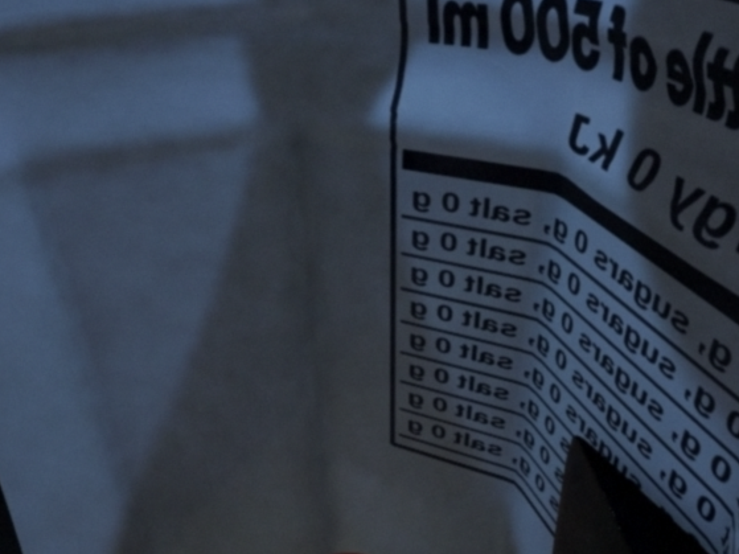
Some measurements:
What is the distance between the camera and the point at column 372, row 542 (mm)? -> 105 mm.
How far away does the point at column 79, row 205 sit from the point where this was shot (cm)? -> 6.9 cm.
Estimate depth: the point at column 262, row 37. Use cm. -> 6.9 cm.
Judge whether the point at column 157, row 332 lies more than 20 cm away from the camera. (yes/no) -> No.
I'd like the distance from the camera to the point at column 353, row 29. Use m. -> 0.068 m.
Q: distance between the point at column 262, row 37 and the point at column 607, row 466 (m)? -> 0.051 m.
